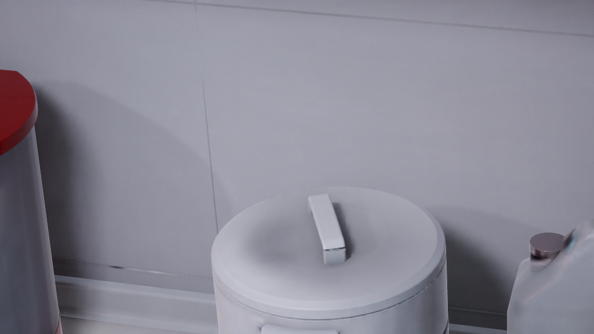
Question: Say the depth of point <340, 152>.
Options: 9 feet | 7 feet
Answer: 7 feet

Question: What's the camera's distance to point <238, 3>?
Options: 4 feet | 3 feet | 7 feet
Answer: 7 feet

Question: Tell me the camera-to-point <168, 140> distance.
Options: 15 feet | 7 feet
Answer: 7 feet

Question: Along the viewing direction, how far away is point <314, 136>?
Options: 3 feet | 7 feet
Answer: 7 feet

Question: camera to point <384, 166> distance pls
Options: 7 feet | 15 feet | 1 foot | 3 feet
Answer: 7 feet

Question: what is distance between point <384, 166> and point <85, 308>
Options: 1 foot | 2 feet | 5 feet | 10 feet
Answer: 1 foot

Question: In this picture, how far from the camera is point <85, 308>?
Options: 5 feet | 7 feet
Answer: 7 feet

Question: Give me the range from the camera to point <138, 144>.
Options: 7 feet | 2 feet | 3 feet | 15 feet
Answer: 7 feet

